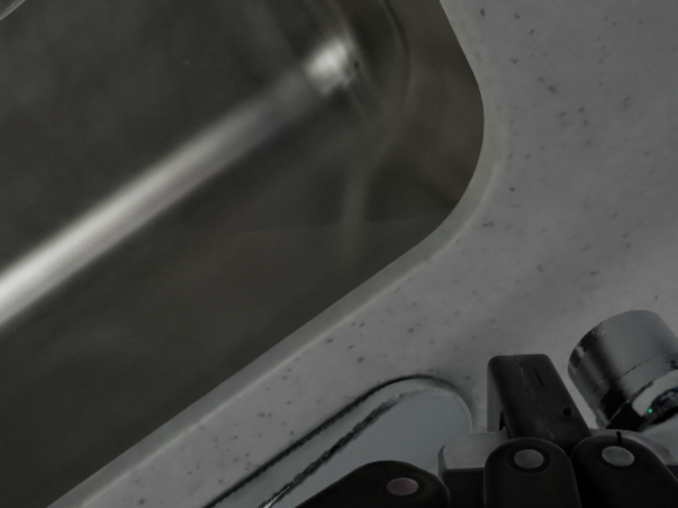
Q1. Now find how far the chrome sink tap located at 648,390 is from pixel 274,229.
A1. 9.6in

Q2. Now find how far pixel 414,441 is from pixel 42,248.
A2. 7.7in

Q3. Now find how far pixel 479,315 is from pixel 27,448.
A3. 7.3in

Q4. Now find how far pixel 169,187 is from pixel 12,443.
A4. 5.1in

